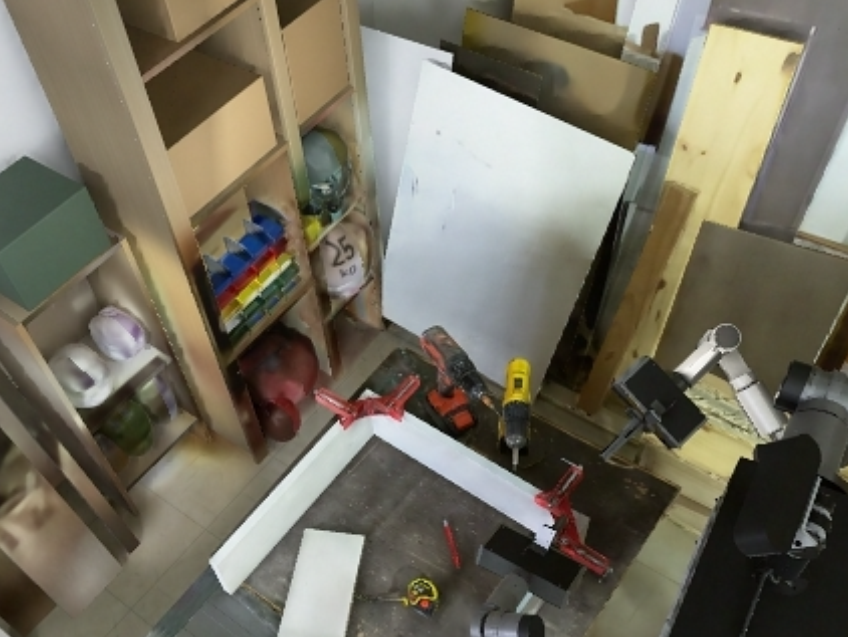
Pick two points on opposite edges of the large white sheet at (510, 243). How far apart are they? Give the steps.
True span ≈ 65.8 cm
Edges: (398, 196), (586, 276)
Span in pixels = √((586 - 398)² + (276 - 196)²) = 204 px
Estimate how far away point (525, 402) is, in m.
1.585
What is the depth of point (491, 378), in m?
2.961
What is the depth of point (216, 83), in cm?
207.9
